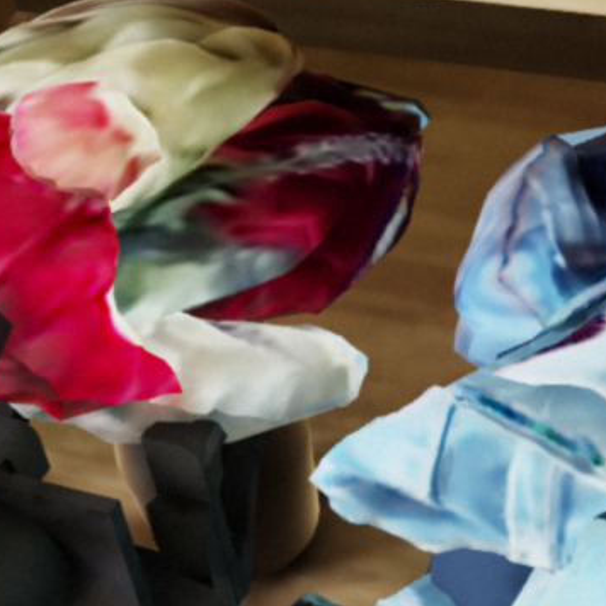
<question>Compute the depth of the point at <104, 184> in camera coordinates.
Options: 44.3 centimeters | 71.3 centimeters | 27.6 centimeters</question>
<answer>71.3 centimeters</answer>
<question>i need the depth for the point at <232, 196>
Options: 118.7 centimeters | 46.6 centimeters | 74.4 centimeters | 189.3 centimeters</question>
<answer>74.4 centimeters</answer>
<question>Compute the depth of the point at <463, 540> in camera coordinates.
Options: 65.0 centimeters | 44.1 centimeters</question>
<answer>65.0 centimeters</answer>
<question>In this image, is the point at <380, 5> over 200 centimeters away from the camera?
Options: Yes | No</question>
<answer>No</answer>
<question>Given 100 centimeters, is the point at <484, 557> nearer the camera than that?
Options: No | Yes</question>
<answer>Yes</answer>
<question>Can you tell how far the point at <468, 60> is from the camera?
Options: 103.2 centimeters | 51.3 centimeters</question>
<answer>103.2 centimeters</answer>
<question>Could you estimate how far the point at <62, 293> is from the camera?
Options: 124.4 centimeters | 70.7 centimeters | 22.8 centimeters | 40.1 centimeters</question>
<answer>70.7 centimeters</answer>
